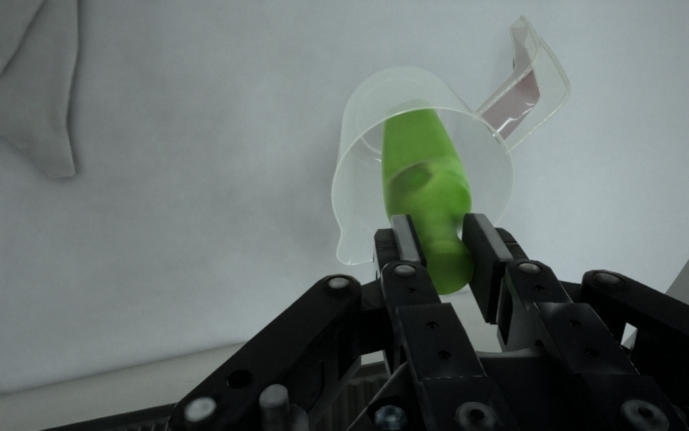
Input: is the spot at pixel (683, 234) further away than 18 cm from cam
Output: Yep
Input: The spot at pixel (205, 73) vs the spot at pixel (677, 241): is the first one farther from the camera?
Output: Nope
Input: Could you estimate how far the spot at pixel (461, 9) is from the camera, in cm? Number only.
Output: 25.2
Input: Please tell me the depth of the spot at pixel (685, 10) as seen from the camera. Answer in cm. Number only.
Output: 25.5
